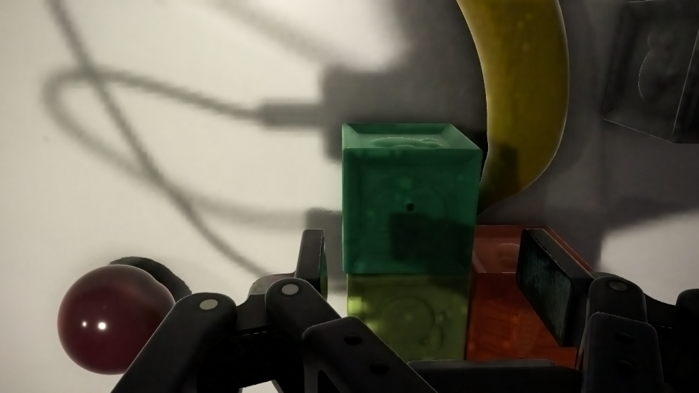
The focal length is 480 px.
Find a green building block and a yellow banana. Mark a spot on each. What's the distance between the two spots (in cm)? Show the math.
Green building block: pixel (432, 170), depth: about 18.8 cm
Yellow banana: pixel (515, 132), depth: about 20.3 cm
Gap across the image: about 4.2 cm
Depth gap = 20.3 - 18.8 = 1.5 cm
Total distance = sqrt(gap across the image^2 + depth gap^2) = sqrt(4.2^2 + 1.5^2) = 4.5 cm
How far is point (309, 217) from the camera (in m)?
0.248
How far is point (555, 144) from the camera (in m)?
0.206
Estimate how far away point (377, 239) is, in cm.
19.7
